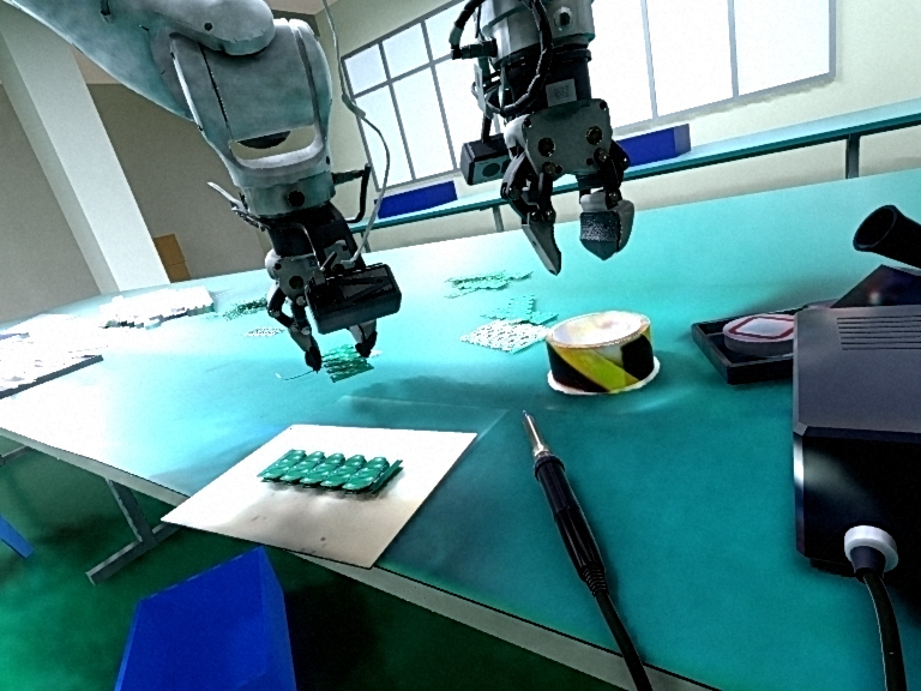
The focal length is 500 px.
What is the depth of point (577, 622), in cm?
21.8
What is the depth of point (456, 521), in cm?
30.1
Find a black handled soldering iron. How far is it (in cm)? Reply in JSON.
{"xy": [572, 512], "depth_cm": 26.0}
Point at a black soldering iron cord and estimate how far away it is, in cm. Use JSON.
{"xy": [888, 646], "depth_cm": 16.2}
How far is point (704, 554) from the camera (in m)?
0.236
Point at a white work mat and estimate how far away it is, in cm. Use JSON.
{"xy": [286, 511], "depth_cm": 35.0}
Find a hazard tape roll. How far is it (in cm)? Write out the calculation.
Pixel: (596, 366)
Opposite edges: (549, 359), (652, 347)
Size in the image = √((652 - 549)² + (359 - 347)²) = 104 px
Physical size ≈ 8.4 cm
Distance from the camera = focal length · physical size / size in the image = 500 · 8.4 / 104 = 40.4 cm
